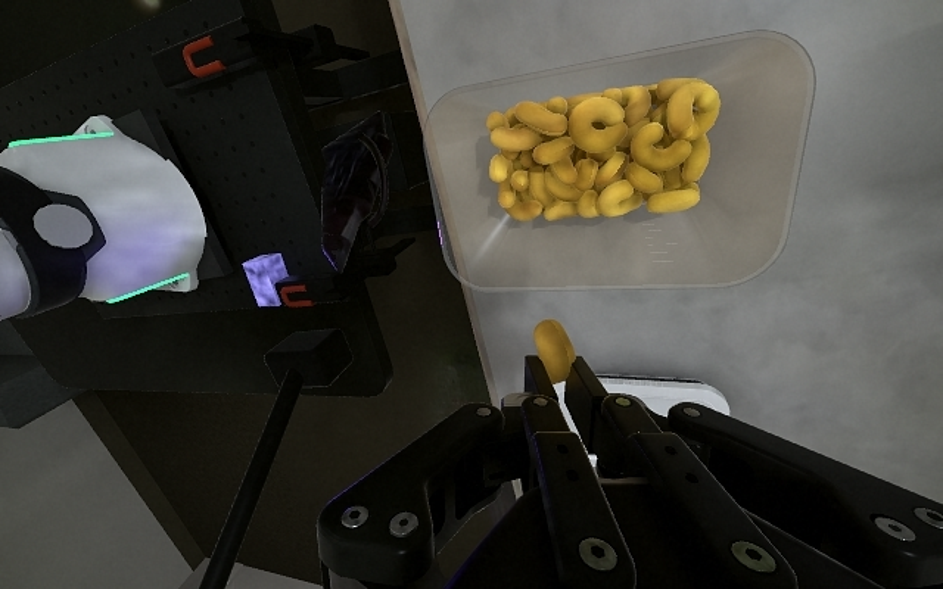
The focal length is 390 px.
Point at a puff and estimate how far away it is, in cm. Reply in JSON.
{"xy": [557, 349], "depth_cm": 15.4}
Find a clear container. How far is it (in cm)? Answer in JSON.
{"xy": [584, 259], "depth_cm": 22.4}
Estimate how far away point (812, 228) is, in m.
0.286
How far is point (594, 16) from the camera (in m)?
0.269
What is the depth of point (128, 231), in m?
0.348
